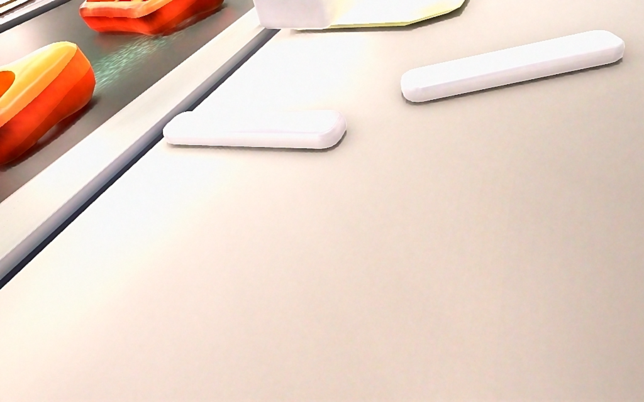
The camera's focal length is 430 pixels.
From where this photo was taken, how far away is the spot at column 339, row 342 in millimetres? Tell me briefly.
Close to 103 millimetres.

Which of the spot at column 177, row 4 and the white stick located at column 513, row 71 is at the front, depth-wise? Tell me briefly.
The white stick located at column 513, row 71 sits closer.

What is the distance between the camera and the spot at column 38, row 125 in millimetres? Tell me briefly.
Roughly 228 millimetres from the viewpoint.

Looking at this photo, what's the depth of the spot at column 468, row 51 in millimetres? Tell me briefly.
The depth is 207 millimetres.

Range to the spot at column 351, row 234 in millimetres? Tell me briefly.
129 millimetres, roughly.

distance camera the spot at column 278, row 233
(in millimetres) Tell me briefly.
Looks like 137 millimetres.

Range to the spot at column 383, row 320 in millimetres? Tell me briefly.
I'd say 105 millimetres.

